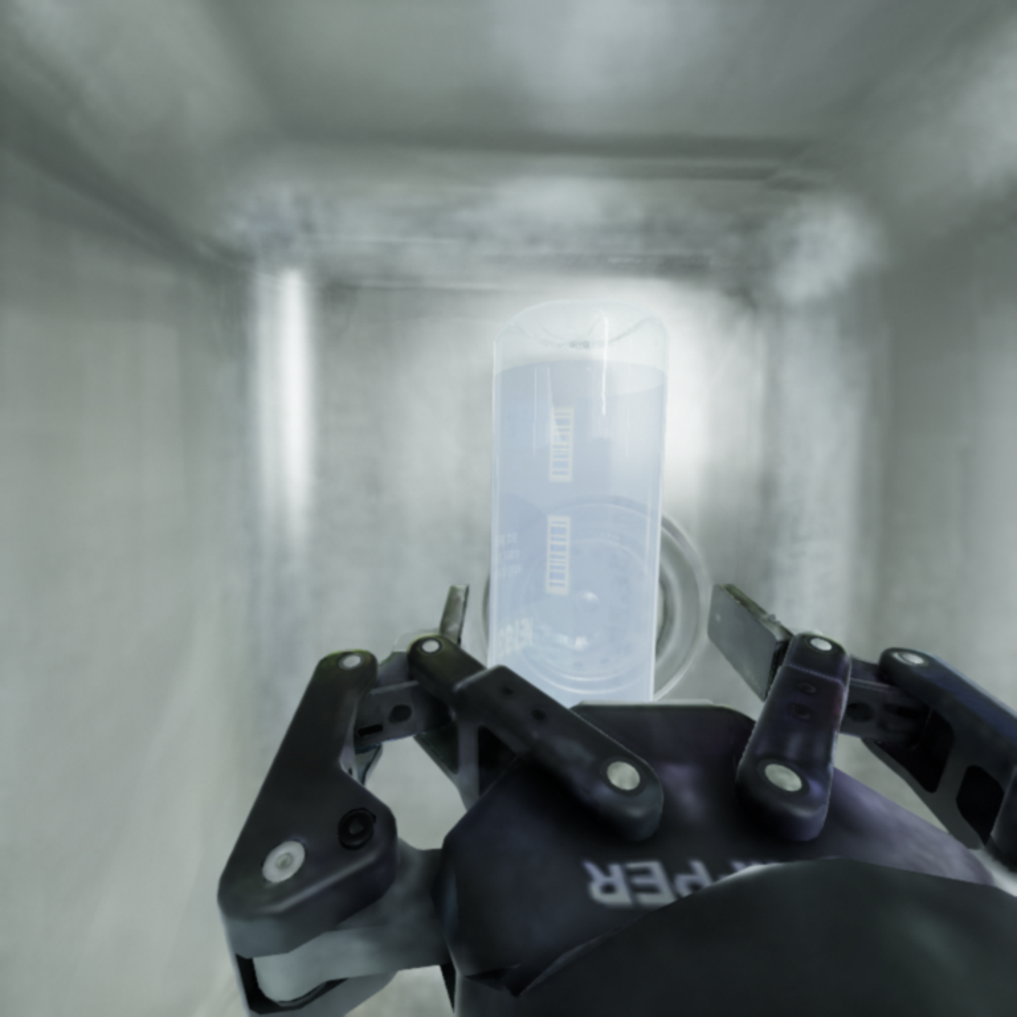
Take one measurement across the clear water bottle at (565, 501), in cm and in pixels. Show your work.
Actual size ≈ 6.6 cm
Edges: (491, 499), (662, 505)
Size in the image = √((662 − 491)² + (505 − 499)²) = 171 px
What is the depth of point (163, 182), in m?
0.156
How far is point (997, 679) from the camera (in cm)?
14.7
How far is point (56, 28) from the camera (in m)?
0.112
